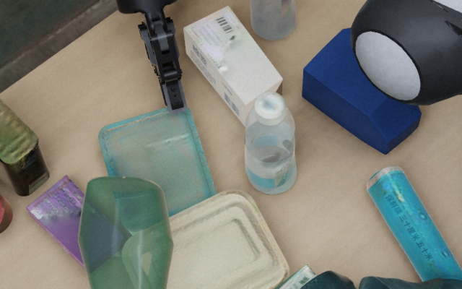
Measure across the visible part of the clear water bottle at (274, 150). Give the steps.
True size ~ 5.4 cm
Edge pixels: (244, 150), (294, 150)
Size in pixels = 294 - 244 = 50 px
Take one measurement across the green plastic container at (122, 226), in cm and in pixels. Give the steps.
True size ~ 9.4 cm
Edge pixels: (78, 232), (171, 232)
Size in pixels = 171 - 78 = 93 px
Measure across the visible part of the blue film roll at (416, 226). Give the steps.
True size ~ 4.5 cm
Edge pixels: (396, 239), (431, 218)
Size in pixels = sqrt((431 - 396)**2 + (239 - 218)**2) = 41 px
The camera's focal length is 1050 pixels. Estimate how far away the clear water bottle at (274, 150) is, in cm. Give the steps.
Distance from the camera = focal length * true size / size in pixels = 1050 * 5.4 / 50 = 113.4 cm
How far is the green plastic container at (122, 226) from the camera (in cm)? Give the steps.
Distance from the camera = focal length * true size / size in pixels = 1050 * 9.4 / 93 = 106.1 cm
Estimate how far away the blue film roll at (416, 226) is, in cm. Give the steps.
Distance from the camera = focal length * true size / size in pixels = 1050 * 4.5 / 41 = 115.2 cm
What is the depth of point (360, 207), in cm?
121.2
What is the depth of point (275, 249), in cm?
114.4
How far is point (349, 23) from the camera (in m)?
1.336
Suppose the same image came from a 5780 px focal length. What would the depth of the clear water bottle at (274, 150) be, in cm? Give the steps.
Distance from the camera = focal length * true size / size in pixels = 5780 * 5.4 / 50 = 624.2 cm
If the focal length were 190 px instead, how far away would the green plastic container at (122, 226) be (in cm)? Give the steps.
Distance from the camera = focal length * true size / size in pixels = 190 * 9.4 / 93 = 19.2 cm
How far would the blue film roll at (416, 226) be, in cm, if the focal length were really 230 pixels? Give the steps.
Distance from the camera = focal length * true size / size in pixels = 230 * 4.5 / 41 = 25.2 cm
